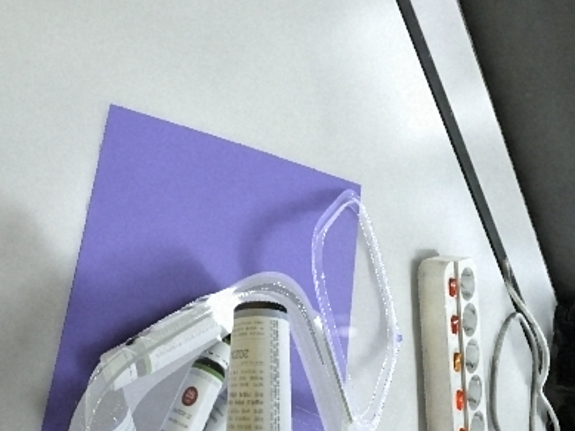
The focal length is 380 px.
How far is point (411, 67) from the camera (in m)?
0.48
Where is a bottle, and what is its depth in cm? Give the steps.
Pixel: (263, 332)
Edges: (228, 404), (290, 404)
Size in pixels = 290 - 228 = 62 px
Physical size ≈ 2.3 cm
Depth = focal length × physical size / size in pixels = 380 × 2.3 / 62 = 14.1 cm
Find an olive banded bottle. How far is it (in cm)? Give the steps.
Pixel: (189, 409)
Edges: (168, 410), (203, 427)
Size in pixels = √((203 - 168)² + (427 - 410)²) = 39 px
Physical size ≈ 2.4 cm
Depth = focal length × physical size / size in pixels = 380 × 2.4 / 39 = 23.4 cm
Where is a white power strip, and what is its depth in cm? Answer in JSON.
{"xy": [448, 275], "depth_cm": 42.9}
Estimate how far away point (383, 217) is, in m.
0.42
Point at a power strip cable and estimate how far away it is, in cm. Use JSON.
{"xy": [497, 350], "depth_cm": 56.3}
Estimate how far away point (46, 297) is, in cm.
21.3
